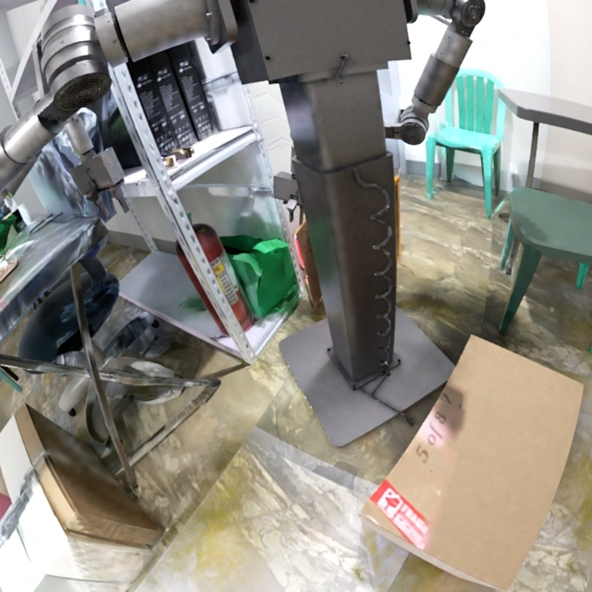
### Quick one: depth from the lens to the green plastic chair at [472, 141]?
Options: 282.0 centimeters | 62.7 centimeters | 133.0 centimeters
133.0 centimeters

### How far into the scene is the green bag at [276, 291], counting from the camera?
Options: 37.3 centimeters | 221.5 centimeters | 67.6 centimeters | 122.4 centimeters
122.4 centimeters

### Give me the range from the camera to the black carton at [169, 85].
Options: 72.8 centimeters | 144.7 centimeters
72.8 centimeters

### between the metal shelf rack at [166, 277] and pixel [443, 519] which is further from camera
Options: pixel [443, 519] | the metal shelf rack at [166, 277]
the metal shelf rack at [166, 277]

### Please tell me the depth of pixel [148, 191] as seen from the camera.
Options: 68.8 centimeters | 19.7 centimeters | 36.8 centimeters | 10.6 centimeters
68.8 centimeters

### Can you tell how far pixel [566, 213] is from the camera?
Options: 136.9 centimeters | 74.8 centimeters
74.8 centimeters

